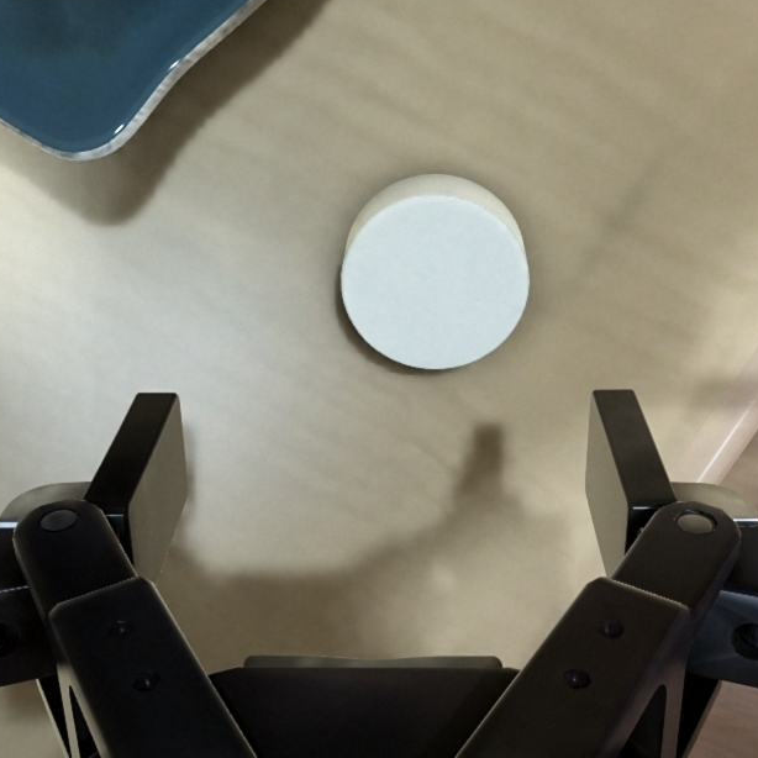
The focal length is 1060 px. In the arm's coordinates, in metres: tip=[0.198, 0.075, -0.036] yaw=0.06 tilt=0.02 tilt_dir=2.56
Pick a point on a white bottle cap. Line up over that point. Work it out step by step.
White bottle cap: pixel (436, 258)
Spot straight below the gripper: (398, 303)
Offset right in the picture ≈ 0.009 m
Offset up in the picture ≈ 0.011 m
Picture right, in the arm's axes = (cos(yaw), sin(yaw)) = (cos(0.06), sin(0.06)) = (0.998, 0.060)
Picture up, in the arm's axes = (-sin(yaw), cos(yaw)) = (-0.060, 0.998)
Move = offset right × picture right + offset up × picture up = 0.009 × (0.998, 0.060) + 0.011 × (-0.060, 0.998) = (0.008, 0.012) m
Target = tip + move = (0.198, 0.075) + (0.008, 0.012) = (0.206, 0.087) m
Distance to move = √(0.008² + 0.012²) = 0.014 m
Lined up before moving (within 0.02 m)? 0.014 < 0.02, so yes
